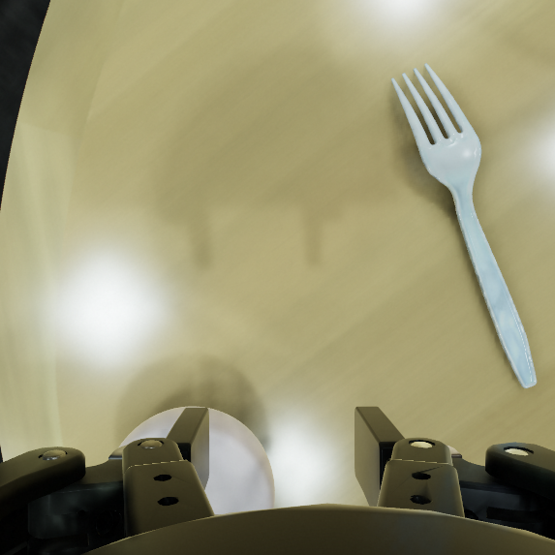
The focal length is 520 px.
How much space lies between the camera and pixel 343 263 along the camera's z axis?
245 mm

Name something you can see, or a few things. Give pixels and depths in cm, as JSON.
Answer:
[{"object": "utensil", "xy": [455, 151], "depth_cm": 22.4}]

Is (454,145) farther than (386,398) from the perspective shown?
No

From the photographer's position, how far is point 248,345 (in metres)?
0.248

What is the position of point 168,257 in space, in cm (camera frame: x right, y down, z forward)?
(-5.1, -1.0, 24.2)

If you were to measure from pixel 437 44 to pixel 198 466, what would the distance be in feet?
0.680

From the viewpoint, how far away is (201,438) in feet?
0.452

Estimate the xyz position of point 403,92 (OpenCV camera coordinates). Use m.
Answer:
(0.057, -0.084, 0.236)

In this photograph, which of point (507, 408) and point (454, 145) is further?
point (507, 408)

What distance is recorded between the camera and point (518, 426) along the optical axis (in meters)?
0.257

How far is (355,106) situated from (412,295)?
92mm

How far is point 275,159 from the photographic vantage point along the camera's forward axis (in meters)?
0.238

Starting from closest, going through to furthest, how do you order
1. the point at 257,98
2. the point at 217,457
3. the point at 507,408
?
the point at 217,457
the point at 257,98
the point at 507,408

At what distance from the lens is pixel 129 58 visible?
231 millimetres

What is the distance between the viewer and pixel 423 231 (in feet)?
0.801

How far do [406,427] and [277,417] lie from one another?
64 millimetres

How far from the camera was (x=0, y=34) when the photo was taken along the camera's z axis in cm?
74.1
